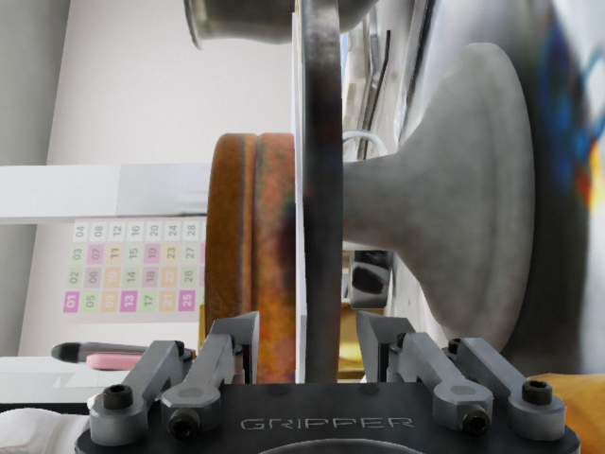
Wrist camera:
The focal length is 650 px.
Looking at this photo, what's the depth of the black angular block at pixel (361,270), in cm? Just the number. 71.3
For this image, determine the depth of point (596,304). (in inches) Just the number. 9.8
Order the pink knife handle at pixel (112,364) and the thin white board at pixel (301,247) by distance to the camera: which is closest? thin white board
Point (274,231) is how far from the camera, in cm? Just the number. 27.7
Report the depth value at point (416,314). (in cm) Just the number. 58.7
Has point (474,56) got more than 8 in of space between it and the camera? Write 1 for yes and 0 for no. 1
